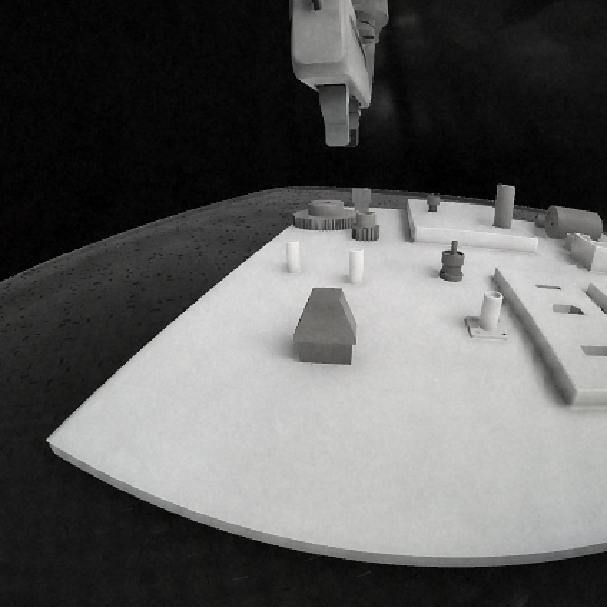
How far is the small grey gear at (x=370, y=232) from where the picture was taken? I need it in mm. Just the number. -> 258
Estimate the depth separation of the large grey gear at (x=315, y=218) relative to the spot at (x=498, y=370). I need it in mm. Just the number. -> 188
What's the distance from my viewpoint to the small grey stepped cylinder at (x=448, y=266)? I need it in mm. Just the number. -> 181
What's the range from the camera to the spot at (x=249, y=307)? I need it in mm. Just the number. -> 163
Depth of the grey small upright block at (x=321, y=342) from the viewer? I need it in mm. Just the number. -> 114
From the camera, how far is the spot at (x=557, y=415)? I need it in mm. Just the number. -> 83
If you measured from the camera, would the spot at (x=531, y=450) or the spot at (x=129, y=235) be closer? -> spot at (x=531, y=450)
How distant is the small grey gear at (x=370, y=232) from the small grey stepped cylinder at (x=448, y=266)? I need it in mm. Just the number. -> 90
